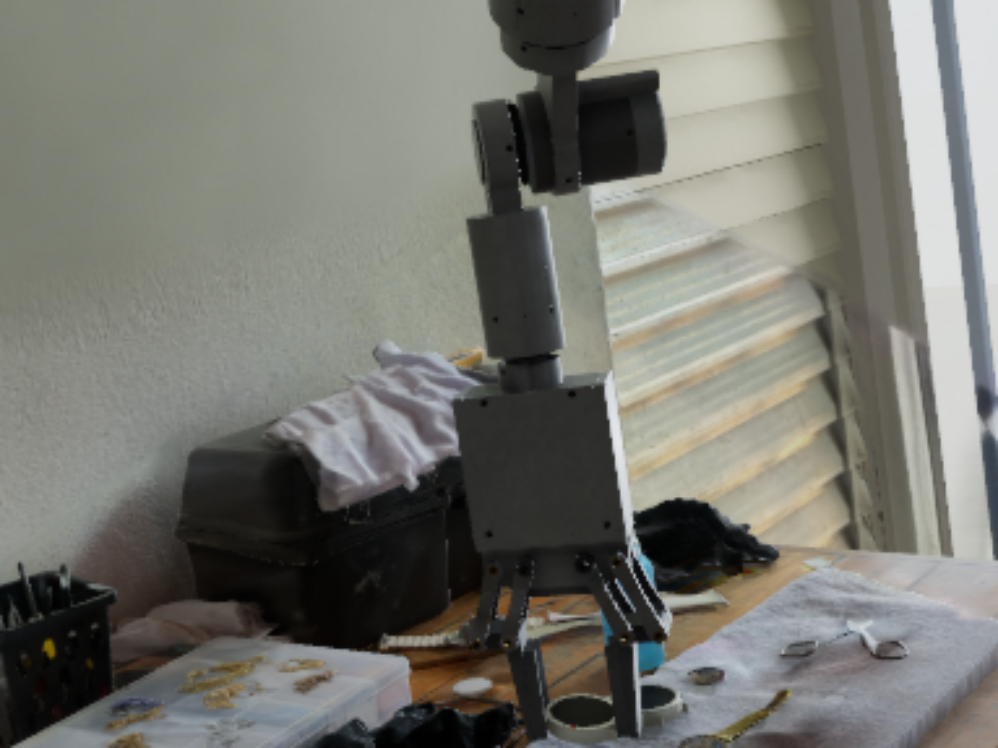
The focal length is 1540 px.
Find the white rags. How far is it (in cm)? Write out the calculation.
Position in the image: (410, 431)
Edge pixels: (356, 378), (429, 471)
Size in the image = √((429 - 356)² + (471 - 378)²) = 118 px
True size ≈ 10.2 cm
Distance from the camera = focal length × true size / size in the image = 1540 × 10.2 / 118 = 133.1 cm
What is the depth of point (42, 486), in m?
1.247
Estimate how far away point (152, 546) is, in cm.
132.4
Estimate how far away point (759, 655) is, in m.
1.049
